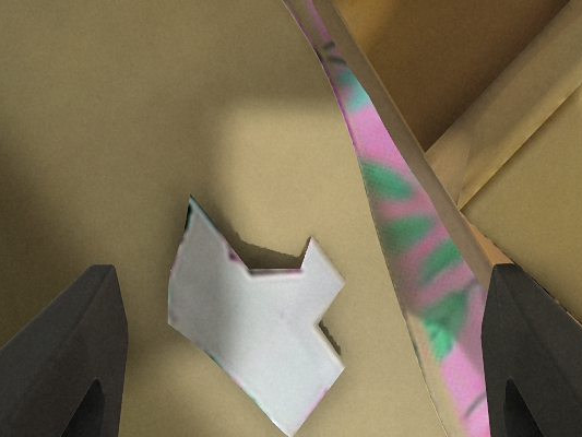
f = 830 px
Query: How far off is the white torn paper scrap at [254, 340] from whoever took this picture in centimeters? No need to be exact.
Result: 24 cm
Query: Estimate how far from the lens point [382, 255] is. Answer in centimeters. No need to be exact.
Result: 25 cm
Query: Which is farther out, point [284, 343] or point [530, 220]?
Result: point [284, 343]
